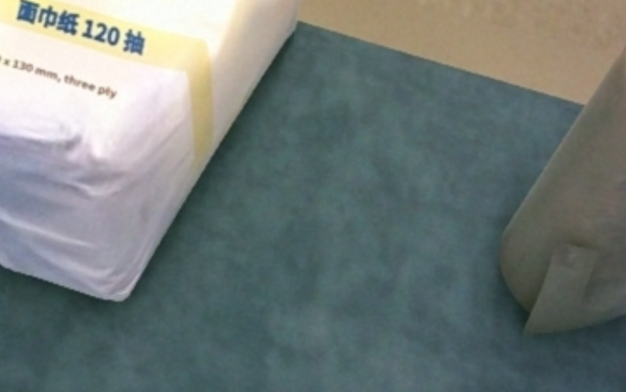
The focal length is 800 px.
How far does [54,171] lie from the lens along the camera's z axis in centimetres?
25.5

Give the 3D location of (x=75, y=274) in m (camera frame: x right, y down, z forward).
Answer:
(-0.093, 0.031, 0.308)

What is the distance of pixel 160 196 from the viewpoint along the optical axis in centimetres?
30.2

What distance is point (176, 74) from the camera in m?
0.274

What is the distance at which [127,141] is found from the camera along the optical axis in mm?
257

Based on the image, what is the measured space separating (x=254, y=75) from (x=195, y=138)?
2.61 inches

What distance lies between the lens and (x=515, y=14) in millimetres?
1499

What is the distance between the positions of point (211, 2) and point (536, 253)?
163mm

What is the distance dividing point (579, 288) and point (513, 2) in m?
1.285

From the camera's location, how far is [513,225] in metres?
0.354

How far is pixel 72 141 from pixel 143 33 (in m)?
0.048

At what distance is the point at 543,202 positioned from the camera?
1.053ft

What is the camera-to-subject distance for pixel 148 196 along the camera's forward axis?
287mm

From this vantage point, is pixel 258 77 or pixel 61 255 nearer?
pixel 61 255

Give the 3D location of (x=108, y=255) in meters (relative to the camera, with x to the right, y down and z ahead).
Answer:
(-0.075, 0.022, 0.289)

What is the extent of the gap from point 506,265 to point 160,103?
174 mm

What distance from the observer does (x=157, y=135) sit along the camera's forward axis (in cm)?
27.1

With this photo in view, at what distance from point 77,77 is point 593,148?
0.582 feet

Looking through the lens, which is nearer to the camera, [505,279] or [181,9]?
[181,9]

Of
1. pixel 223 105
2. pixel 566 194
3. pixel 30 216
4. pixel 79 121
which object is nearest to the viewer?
pixel 79 121

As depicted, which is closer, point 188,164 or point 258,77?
point 188,164

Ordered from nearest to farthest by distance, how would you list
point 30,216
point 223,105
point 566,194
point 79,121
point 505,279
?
point 79,121, point 30,216, point 566,194, point 223,105, point 505,279

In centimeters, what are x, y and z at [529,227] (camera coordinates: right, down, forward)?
(8.7, 1.3, 33.4)
